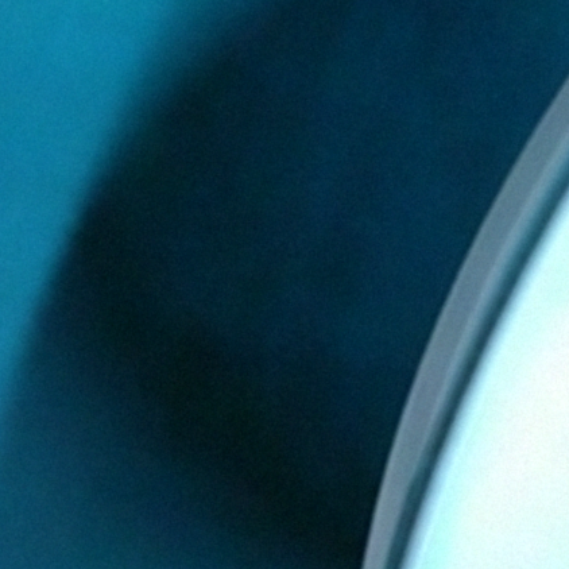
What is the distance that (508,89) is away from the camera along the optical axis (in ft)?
0.47

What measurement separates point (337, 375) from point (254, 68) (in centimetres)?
4.0

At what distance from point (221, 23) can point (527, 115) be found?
3.9cm

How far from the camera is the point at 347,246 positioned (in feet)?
0.48

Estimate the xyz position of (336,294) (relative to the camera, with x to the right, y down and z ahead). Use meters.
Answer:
(0.006, 0.001, 0.147)

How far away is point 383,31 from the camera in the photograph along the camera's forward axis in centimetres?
13.6

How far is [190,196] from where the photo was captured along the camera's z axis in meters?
0.14

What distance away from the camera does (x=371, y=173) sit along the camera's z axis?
0.468 feet

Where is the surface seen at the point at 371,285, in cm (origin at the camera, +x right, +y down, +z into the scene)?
(1.0, 0.0, 14.8)

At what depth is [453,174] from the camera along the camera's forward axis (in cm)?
14.6

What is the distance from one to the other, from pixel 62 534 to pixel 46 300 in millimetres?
29

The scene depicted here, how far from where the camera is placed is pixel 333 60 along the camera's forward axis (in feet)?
0.45

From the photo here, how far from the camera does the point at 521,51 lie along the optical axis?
0.14 m

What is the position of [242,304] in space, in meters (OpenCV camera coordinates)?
(-0.005, 0.002, 0.144)

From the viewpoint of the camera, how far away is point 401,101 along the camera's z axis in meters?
0.14
